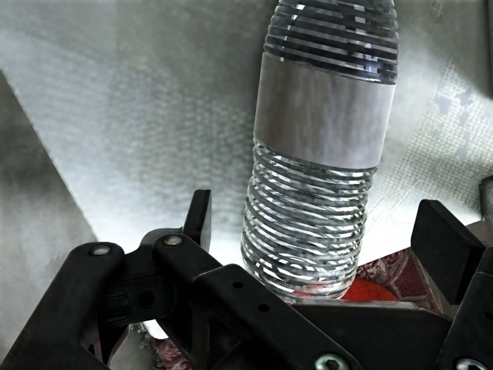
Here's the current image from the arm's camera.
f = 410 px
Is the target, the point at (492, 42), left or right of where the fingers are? Going by the photo, right.
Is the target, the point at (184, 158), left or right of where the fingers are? Going by the photo, left.
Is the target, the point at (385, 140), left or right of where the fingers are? Going by the photo, right.
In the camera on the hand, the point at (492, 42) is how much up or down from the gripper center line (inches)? Jog 2.2in up.
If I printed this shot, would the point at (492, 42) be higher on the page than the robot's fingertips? Yes.
